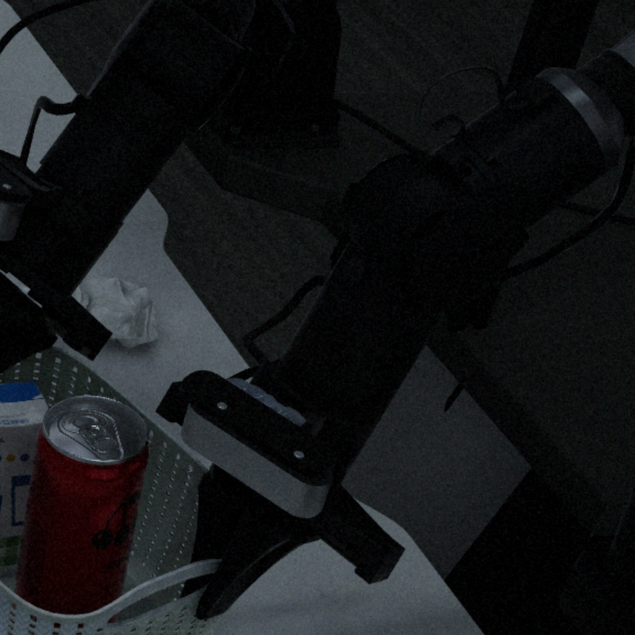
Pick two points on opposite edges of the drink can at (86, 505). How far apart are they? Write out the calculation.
Real size ≈ 5.6 cm
Endpoints: (27, 496), (137, 514)
Size in pixels = √((137 − 27)² + (514 − 496)²) = 111 px
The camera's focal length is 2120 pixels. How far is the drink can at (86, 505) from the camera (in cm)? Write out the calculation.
Distance from the camera = focal length × real size ÷ size in pixels = 2120 × 5.6 ÷ 111 = 107.0 cm
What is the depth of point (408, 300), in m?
0.99
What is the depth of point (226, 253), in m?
3.12
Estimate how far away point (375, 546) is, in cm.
101.5
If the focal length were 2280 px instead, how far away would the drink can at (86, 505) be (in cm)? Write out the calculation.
Distance from the camera = focal length × real size ÷ size in pixels = 2280 × 5.6 ÷ 111 = 115.0 cm
